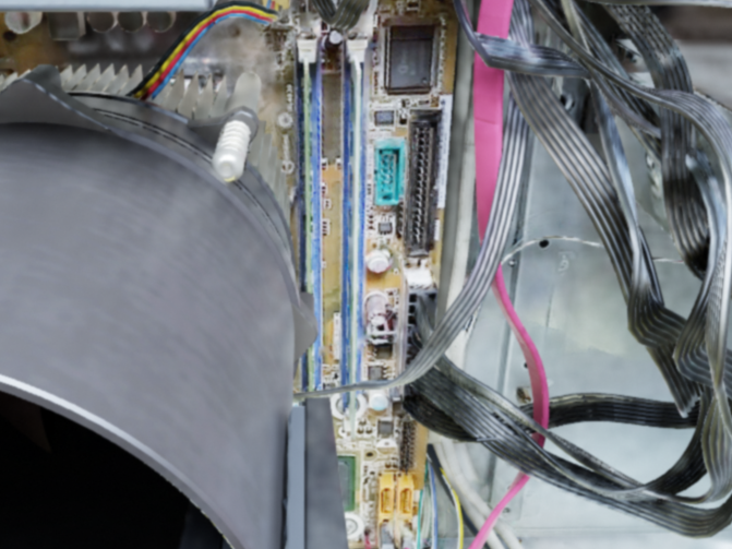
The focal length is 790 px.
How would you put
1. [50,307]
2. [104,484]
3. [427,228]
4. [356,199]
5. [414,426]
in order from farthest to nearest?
[414,426]
[427,228]
[356,199]
[104,484]
[50,307]

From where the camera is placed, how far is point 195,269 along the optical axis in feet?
0.399

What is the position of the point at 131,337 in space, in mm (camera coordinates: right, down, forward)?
(-29, 8, 97)

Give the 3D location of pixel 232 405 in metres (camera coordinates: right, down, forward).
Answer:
(-0.018, 0.018, 0.106)

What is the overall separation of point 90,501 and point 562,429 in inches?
8.76

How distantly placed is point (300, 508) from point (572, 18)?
5.71 inches

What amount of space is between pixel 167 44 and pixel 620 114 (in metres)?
0.141

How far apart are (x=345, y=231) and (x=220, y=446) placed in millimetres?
186

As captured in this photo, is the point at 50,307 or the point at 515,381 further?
the point at 515,381

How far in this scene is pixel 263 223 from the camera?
0.157 metres

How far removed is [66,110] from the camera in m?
0.142

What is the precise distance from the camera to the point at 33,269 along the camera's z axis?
0.097m

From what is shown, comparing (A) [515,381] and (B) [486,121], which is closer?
(B) [486,121]

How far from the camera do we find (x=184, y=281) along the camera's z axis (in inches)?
4.58

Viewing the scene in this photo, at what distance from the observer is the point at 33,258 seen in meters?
0.099

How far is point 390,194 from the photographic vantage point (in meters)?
0.277

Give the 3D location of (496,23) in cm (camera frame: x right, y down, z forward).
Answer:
(3.1, -5.9, 18.8)

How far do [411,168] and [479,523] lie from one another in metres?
0.157

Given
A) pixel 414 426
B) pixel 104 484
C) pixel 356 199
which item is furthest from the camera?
pixel 414 426

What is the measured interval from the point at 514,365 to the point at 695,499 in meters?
0.101

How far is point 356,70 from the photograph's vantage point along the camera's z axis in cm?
22.7

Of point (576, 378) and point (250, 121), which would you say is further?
point (576, 378)

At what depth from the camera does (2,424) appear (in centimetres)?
19.4
